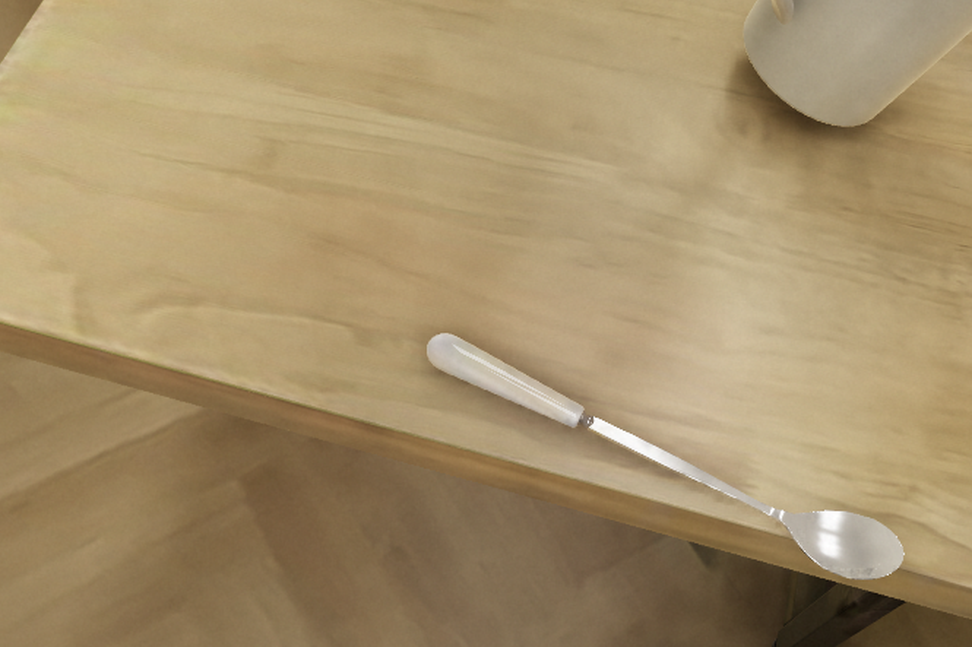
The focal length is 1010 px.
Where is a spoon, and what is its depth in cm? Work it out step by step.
Pixel: (873, 557)
Opposite edges: (429, 360), (898, 566)
Apparent size = √((898 − 429)² + (566 − 360)²) = 512 px
Physical size ≈ 17.3 cm
Distance from the camera = focal length × physical size ÷ apparent size = 1010 × 17.3 ÷ 512 = 34.1 cm
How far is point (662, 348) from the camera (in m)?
0.376
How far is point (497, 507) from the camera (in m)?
1.061
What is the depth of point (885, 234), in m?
0.403
